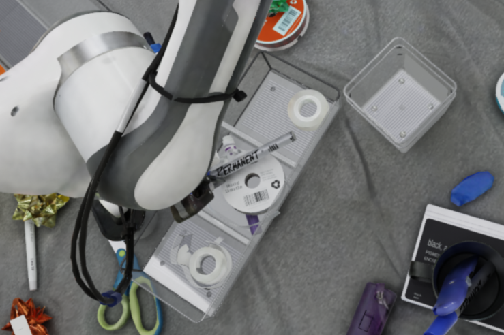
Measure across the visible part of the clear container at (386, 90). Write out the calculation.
True size: about 10.3 cm
Edges: (370, 60), (430, 118)
Size in pixels = sqrt((430 - 370)^2 + (118 - 60)^2) = 83 px
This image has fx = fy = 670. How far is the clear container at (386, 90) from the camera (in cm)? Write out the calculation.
Depth = focal length * true size / size in pixels = 670 * 10.3 / 83 = 83.1 cm
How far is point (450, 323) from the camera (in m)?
0.653
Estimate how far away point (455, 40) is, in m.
0.905
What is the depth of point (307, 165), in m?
0.883
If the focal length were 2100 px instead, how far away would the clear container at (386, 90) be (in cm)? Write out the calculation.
Depth = focal length * true size / size in pixels = 2100 * 10.3 / 83 = 260.6 cm
